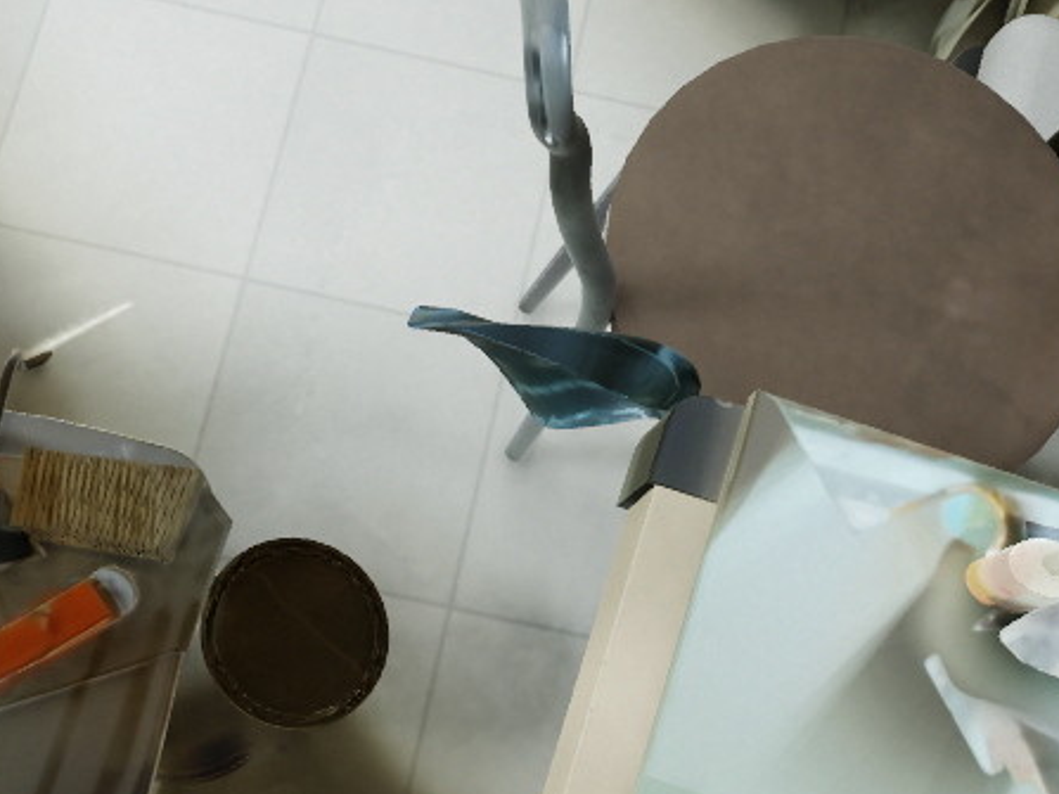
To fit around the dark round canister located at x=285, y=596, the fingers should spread 16.4 cm.
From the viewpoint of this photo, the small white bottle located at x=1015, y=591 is 39.0 cm away.
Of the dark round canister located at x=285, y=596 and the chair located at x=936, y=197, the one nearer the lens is the chair.
